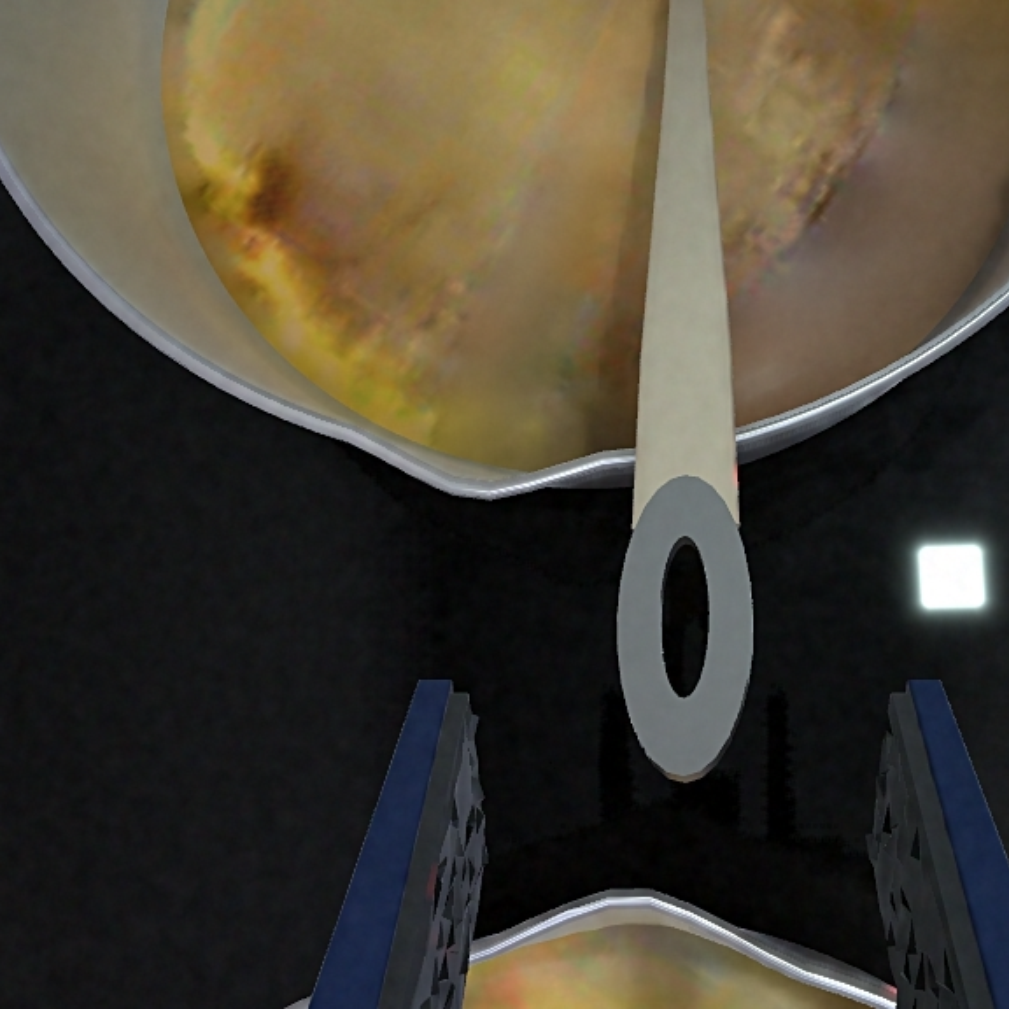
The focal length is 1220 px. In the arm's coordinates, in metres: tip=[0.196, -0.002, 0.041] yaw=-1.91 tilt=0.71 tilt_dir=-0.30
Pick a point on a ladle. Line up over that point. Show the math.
Ladle: pixel (691, 330)
Where the gripper would land: (681, 764)
Offset right in the picture ≈ 0.001 m
Offset up in the picture ≈ 0.069 m
Picture right, in the arm's axes = (cos(yaw), sin(yaw)) = (cos(-1.91), sin(-1.91)) = (-0.333, -0.943)
Picture up, in the arm's axes = (-sin(yaw), cos(yaw)) = (0.943, -0.333)
Move = offset right * picture right + offset up * picture up = 0.001 * (-0.333, -0.943) + 0.069 * (0.943, -0.333) = (0.065, -0.024) m
Goal = tip + move = (0.196, -0.002) + (0.065, -0.024) = (0.261, -0.026) m
Length of the move = sqrt(0.065^2 + (-0.024)^2) = 0.069 m
Lined up before moving (within 0.02 m)? 0.069 >= 0.02, so no
